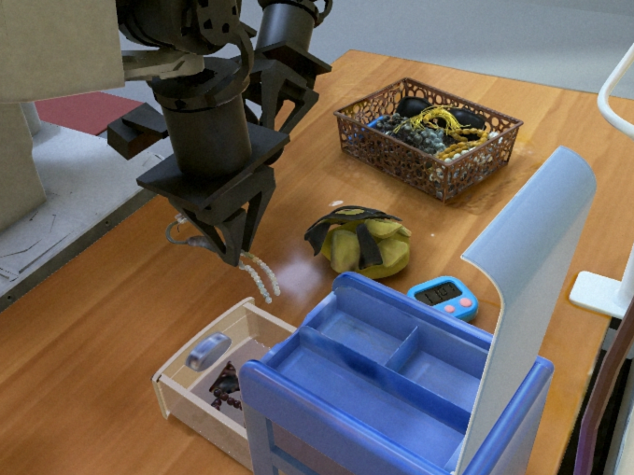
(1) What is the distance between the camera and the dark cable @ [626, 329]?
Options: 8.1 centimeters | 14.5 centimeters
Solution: 14.5 centimeters
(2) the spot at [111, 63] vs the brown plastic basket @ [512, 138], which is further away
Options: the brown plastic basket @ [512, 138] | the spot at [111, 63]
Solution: the brown plastic basket @ [512, 138]
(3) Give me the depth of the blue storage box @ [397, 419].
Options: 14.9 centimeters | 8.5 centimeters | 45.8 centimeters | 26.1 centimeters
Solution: 45.8 centimeters
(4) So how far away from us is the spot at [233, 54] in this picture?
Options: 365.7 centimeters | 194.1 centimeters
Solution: 194.1 centimeters
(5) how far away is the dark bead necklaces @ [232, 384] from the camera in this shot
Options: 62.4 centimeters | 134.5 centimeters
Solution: 62.4 centimeters
